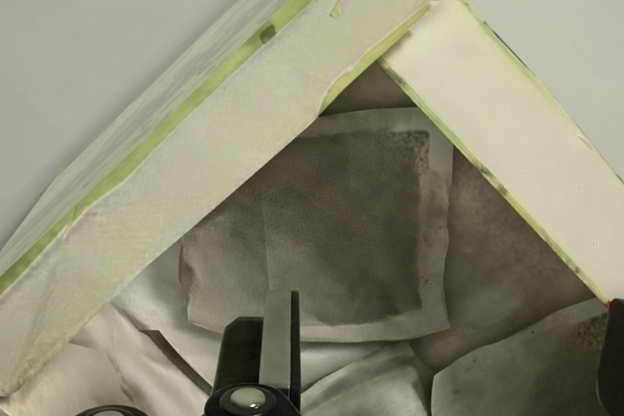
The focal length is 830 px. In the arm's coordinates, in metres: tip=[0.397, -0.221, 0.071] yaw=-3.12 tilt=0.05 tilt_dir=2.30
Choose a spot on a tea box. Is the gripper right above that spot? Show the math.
Tea box: at (272, 85)
Spot straight below the gripper: (398, 223)
Error right in the picture ~ -0.035 m
Error up in the picture ~ 0.047 m
Picture right, in the arm's axes = (cos(yaw), sin(yaw)) = (cos(-3.12), sin(-3.12)) = (-1.000, -0.022)
Picture up, in the arm's axes = (-sin(yaw), cos(yaw)) = (0.022, -1.000)
Move = error right * picture right + error up * picture up = -0.035 * (-1.000, -0.022) + 0.047 * (0.022, -1.000) = (0.036, -0.046) m
Target = tip + move = (0.397, -0.221) + (0.036, -0.046) = (0.433, -0.267) m
Length of the move = sqrt(0.036**2 + (-0.046)**2) = 0.058 m
Lined up (within 0.02 m)? 0.058 >= 0.02, so no
